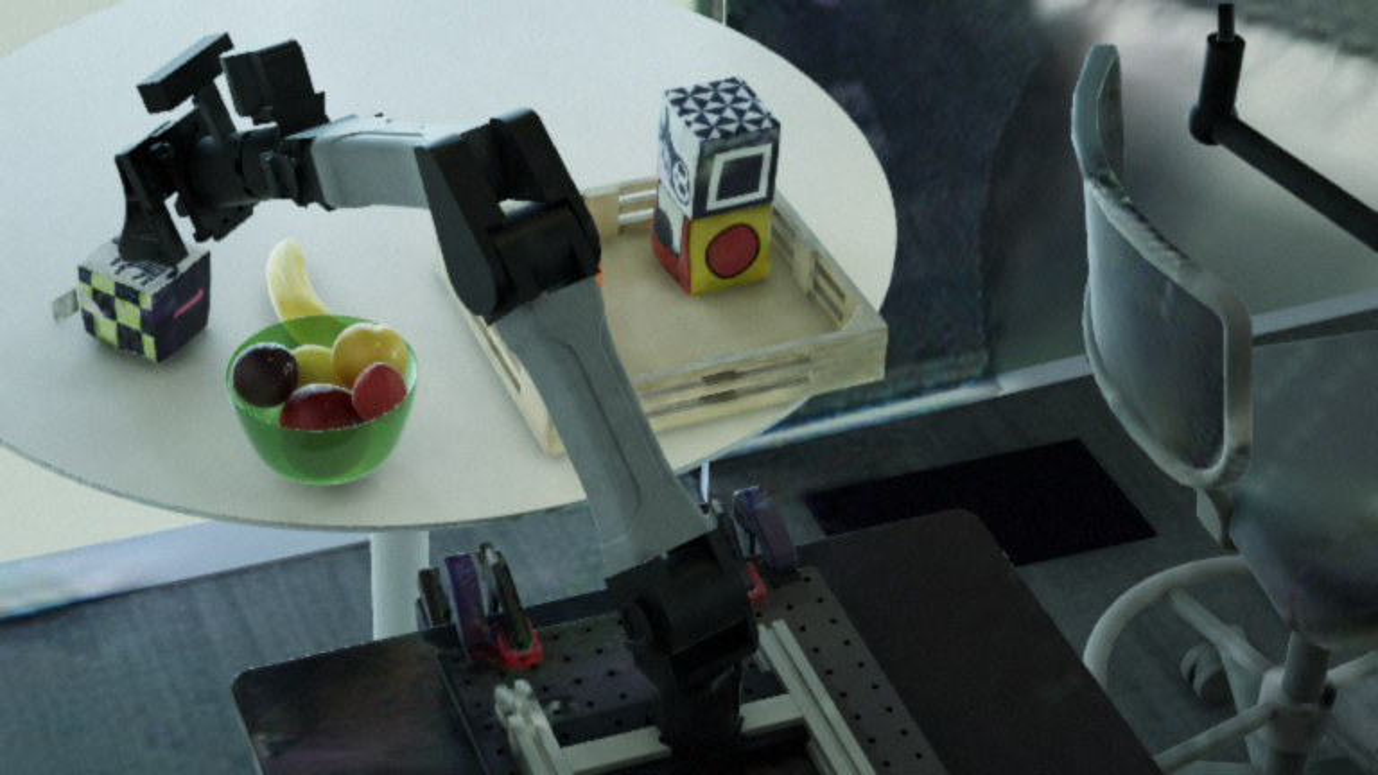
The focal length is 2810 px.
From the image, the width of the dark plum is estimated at 5 cm.
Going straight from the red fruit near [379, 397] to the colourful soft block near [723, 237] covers 39 cm.
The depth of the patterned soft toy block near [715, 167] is 235 cm.
